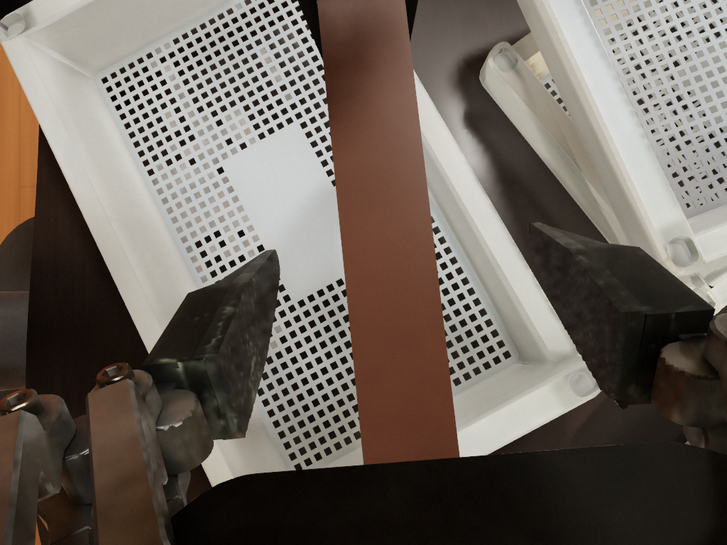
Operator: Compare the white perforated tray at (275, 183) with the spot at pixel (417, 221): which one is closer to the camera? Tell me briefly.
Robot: Should be the spot at pixel (417, 221).
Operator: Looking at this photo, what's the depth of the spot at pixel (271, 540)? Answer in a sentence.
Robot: I'd estimate 49 mm.
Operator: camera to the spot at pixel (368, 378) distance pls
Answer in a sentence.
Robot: I'd estimate 123 mm.
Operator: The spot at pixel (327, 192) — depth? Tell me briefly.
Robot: 452 mm from the camera.
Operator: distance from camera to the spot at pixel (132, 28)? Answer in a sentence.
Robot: It's roughly 453 mm from the lens.
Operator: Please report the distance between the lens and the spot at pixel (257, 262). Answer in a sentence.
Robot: That's 124 mm.
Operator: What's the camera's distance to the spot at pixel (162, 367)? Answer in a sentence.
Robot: It's roughly 84 mm from the lens.
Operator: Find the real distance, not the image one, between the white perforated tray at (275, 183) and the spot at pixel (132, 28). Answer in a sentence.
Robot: They're about 198 mm apart.
